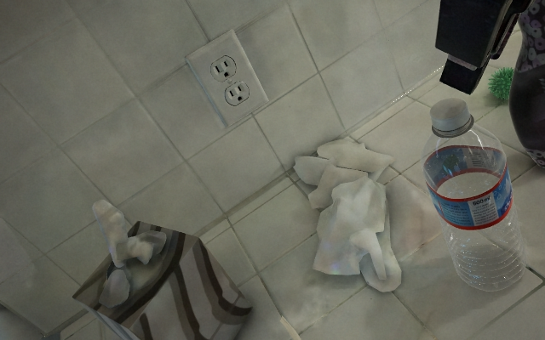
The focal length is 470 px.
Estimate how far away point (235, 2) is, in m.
0.575
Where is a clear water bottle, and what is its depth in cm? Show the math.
Position in the image: (477, 167)
Opposite edges: (437, 216), (512, 193)
Apparent size = √((512 - 437)² + (216 - 193)²) = 78 px
Actual size ≈ 6.2 cm
Distance = focal length · actual size / apparent size = 470 · 6.2 / 78 = 37.4 cm
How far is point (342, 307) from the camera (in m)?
0.500
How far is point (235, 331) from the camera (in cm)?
53.1
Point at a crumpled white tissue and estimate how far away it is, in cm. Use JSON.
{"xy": [364, 228], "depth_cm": 53.2}
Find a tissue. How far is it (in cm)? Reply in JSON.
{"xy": [111, 231], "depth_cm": 50.6}
